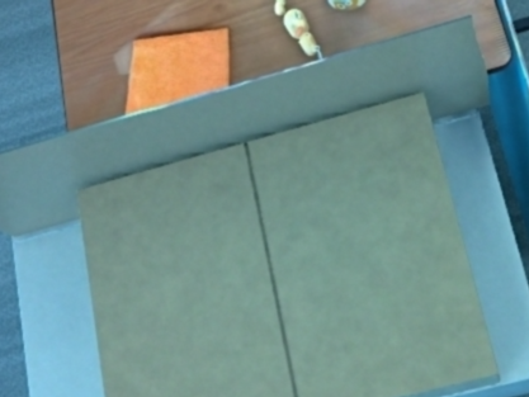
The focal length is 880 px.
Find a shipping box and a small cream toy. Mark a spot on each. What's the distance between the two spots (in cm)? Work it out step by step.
Shipping box: pixel (264, 332), depth: about 112.4 cm
Small cream toy: pixel (307, 43), depth: about 121.6 cm
Difference in the image plane: about 39.2 cm
Depth difference = 121.6 - 112.4 = 9.2 cm
Distance = sqrt(difference in the image plane^2 + depth difference^2) = sqrt(39.2^2 + 9.2^2) = 40.3 cm
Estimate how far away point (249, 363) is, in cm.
111.8
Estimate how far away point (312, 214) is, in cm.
115.1
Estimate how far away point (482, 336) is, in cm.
107.0
